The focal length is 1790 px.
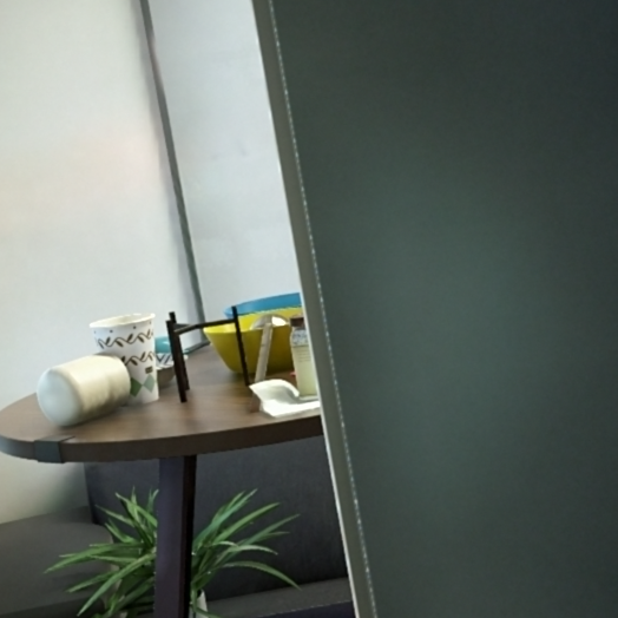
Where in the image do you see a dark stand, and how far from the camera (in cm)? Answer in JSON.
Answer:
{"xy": [181, 372], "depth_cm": 233.8}

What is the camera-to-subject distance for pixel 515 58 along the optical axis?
88.4cm

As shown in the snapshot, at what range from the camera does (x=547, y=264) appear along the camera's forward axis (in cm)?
89.9

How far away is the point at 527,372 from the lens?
2.966 feet

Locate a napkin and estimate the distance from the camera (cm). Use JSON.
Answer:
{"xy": [276, 390], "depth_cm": 220.3}

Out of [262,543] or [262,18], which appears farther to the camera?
[262,543]

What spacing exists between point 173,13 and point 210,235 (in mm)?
488

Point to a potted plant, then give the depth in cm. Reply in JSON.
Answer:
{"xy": [149, 533], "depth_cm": 334.0}

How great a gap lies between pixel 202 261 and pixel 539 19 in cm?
308.7

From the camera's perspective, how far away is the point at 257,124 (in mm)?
3926

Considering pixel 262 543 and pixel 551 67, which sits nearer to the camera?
pixel 551 67

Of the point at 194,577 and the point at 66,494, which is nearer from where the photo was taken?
the point at 194,577

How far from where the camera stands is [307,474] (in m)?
3.741

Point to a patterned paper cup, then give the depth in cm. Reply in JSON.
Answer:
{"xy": [127, 336], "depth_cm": 236.1}

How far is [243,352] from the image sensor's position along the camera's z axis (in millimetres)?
2385

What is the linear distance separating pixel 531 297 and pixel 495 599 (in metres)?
0.157

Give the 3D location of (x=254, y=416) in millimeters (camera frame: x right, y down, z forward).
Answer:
(-66, 130, 2159)

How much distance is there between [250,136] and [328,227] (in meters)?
3.065

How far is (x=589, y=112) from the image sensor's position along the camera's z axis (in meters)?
0.891

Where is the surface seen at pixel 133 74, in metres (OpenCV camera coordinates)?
(-0.383, -0.512, 3.916)

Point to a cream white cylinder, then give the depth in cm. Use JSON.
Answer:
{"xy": [107, 388], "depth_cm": 232.1}

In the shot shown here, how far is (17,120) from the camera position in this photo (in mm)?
3902
